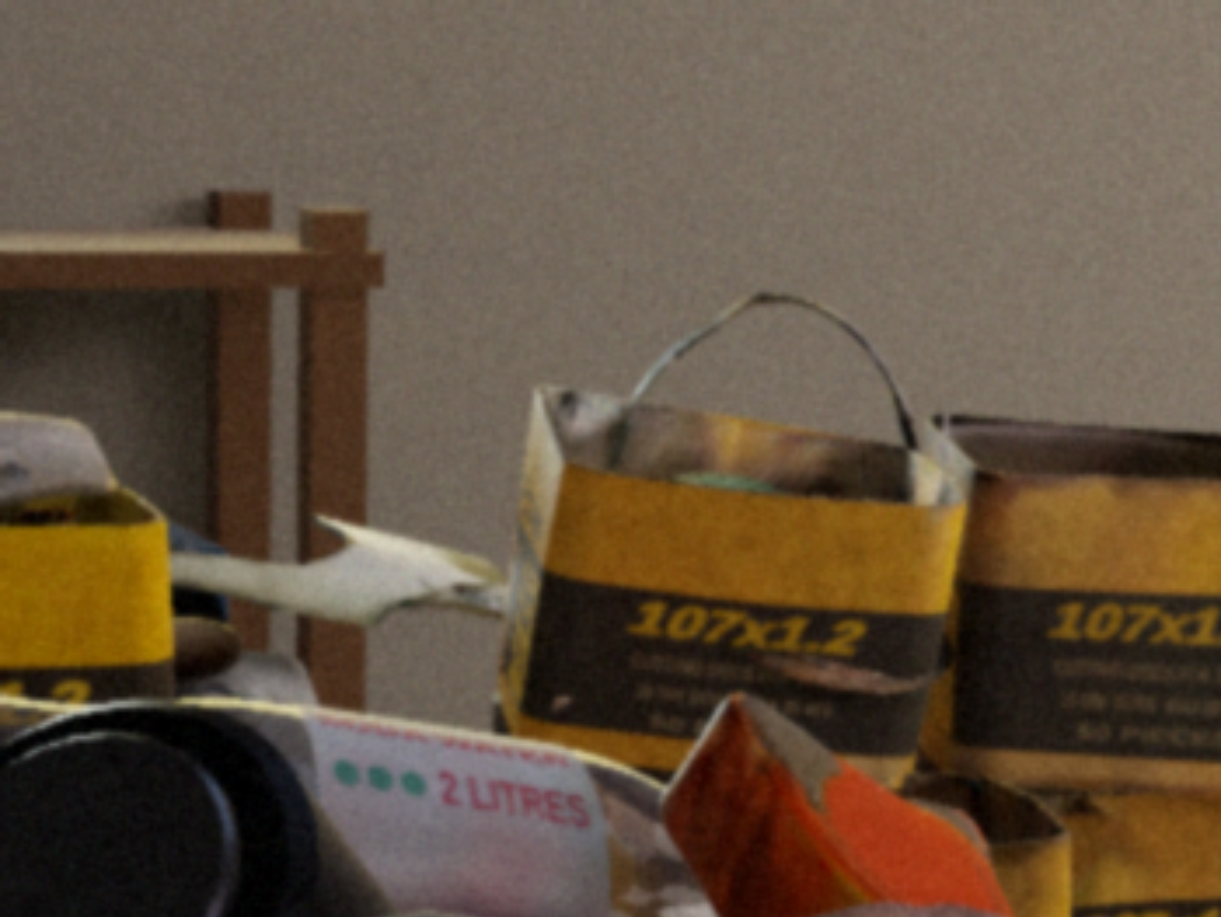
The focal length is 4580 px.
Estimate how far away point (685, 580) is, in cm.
142.7
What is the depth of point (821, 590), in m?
1.432
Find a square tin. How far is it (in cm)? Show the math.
Location: (647, 535)
Endpoints: (517, 515), (958, 550)
Apparent span = sqrt((958 - 517)**2 + (550 - 515)**2) = 442 px
Actual span ~ 14.4 cm
Depth = focal length * actual span / apparent span = 4580 * 14.4 / 442 = 149.2 cm
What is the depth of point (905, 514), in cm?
143.0
